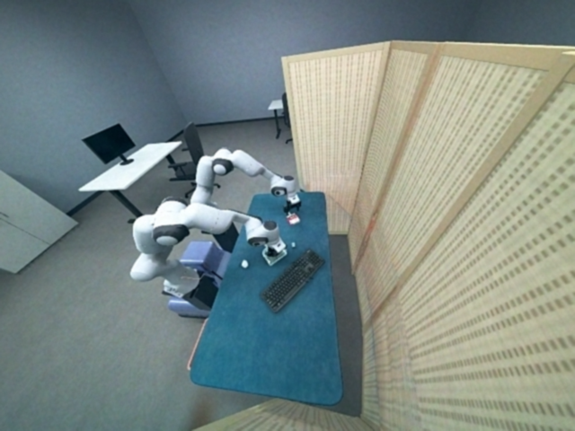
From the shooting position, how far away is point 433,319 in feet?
1.62

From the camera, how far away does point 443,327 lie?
0.45 m

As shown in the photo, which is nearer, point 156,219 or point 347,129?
point 156,219

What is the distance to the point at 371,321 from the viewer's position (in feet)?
3.87

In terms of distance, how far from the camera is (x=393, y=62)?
0.91 metres

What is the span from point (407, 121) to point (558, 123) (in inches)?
22.49

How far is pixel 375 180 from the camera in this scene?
3.789ft

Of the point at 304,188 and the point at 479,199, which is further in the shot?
the point at 304,188

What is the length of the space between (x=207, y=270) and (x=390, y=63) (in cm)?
174.8

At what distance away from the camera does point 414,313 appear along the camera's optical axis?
0.61 m

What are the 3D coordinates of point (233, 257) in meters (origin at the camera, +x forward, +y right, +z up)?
(1.235, -0.395, -0.303)

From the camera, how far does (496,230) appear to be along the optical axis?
33.2 cm

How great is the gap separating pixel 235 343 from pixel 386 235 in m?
1.00

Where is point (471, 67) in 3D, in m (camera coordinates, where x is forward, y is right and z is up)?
(0.455, 0.491, 0.395)

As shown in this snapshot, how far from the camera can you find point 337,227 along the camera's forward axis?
205.9 cm

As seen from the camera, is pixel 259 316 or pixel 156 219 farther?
pixel 259 316

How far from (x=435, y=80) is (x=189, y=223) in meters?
1.04

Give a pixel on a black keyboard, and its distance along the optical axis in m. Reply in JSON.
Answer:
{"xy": [300, 268], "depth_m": 1.091}
